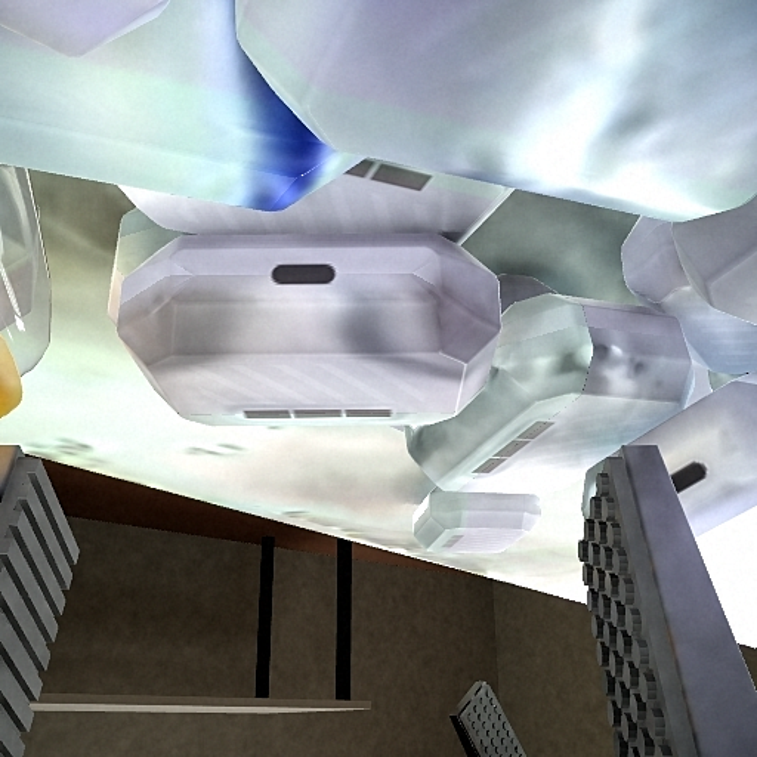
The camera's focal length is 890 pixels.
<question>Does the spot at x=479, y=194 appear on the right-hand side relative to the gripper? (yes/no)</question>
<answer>yes</answer>
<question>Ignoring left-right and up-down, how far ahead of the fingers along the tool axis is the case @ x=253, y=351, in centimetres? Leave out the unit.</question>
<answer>0.9</answer>
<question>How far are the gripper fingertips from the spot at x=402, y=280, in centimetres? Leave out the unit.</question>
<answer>2.8</answer>
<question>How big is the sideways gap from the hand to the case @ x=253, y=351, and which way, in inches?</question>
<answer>left: 0.4</answer>
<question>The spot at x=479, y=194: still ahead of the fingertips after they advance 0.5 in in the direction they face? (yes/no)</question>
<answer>yes</answer>
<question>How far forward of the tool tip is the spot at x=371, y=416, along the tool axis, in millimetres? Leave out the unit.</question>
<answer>19</answer>
